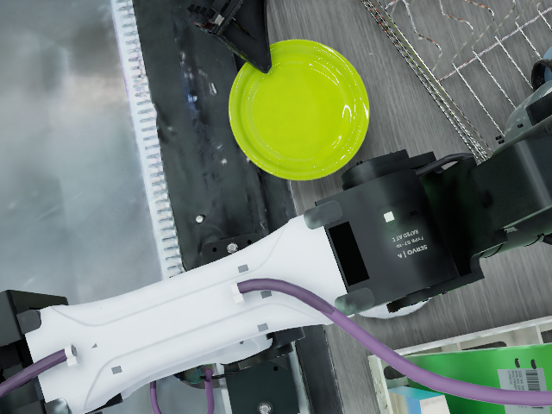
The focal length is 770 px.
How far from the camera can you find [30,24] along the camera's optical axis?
933mm

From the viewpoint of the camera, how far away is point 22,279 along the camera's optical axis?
87.7 cm

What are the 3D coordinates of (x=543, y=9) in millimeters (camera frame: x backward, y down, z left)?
(-926, -237, -320)

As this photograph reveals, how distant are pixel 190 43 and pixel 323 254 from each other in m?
0.56

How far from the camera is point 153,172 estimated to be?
2.950 feet

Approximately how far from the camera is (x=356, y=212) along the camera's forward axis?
430mm

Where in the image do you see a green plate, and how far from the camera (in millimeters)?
(289, 137), 834 millimeters

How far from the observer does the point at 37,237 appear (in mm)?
885

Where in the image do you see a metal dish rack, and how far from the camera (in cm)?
(427, 76), 80.6 cm

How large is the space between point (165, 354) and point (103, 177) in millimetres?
504

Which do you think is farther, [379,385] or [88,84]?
[88,84]

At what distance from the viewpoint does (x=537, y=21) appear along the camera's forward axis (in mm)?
923

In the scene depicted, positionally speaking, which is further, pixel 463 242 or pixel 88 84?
pixel 88 84

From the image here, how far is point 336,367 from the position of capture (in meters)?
0.85

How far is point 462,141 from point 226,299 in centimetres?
54.5

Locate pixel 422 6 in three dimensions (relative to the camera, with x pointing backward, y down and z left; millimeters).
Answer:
(-929, -241, -175)

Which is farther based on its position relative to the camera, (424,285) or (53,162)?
(53,162)

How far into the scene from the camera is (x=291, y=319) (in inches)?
16.79

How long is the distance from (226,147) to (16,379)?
20.23 inches
